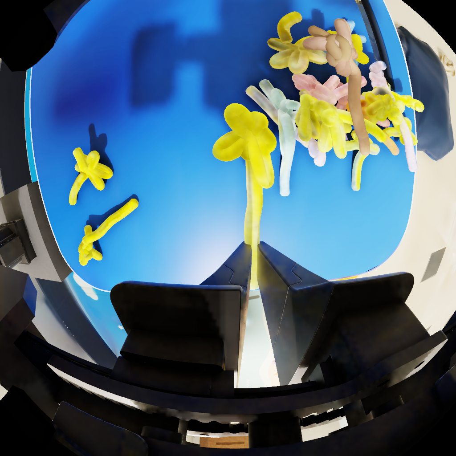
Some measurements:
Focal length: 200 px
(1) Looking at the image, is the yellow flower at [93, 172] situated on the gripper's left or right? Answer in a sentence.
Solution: Horizontally, the yellow flower at [93, 172] is offset from the gripper to the left.
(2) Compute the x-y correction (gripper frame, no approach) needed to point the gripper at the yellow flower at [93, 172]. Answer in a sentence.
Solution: The in-plane displacement from the gripper axis to the yellow flower at [93, 172] amounts to 12.1 centimetres to the left and 4.5 centimetres up.
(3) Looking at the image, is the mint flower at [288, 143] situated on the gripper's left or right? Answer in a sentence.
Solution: Horizontally, the mint flower at [288, 143] is offset from the gripper to the right.
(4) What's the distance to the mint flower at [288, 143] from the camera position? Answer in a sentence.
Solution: The camera is separated from the mint flower at [288, 143] by 11.8 centimetres.
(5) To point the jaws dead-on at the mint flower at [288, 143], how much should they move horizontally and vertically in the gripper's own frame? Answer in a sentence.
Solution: To center the mint flower at [288, 143] on the tool axis, the gripper moves 2.6 centimetres to the right and 6.0 centimetres up.
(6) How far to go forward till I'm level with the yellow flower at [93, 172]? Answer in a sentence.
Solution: The gripper's remaining advance to be level with the yellow flower at [93, 172] is 3.6 centimetres.
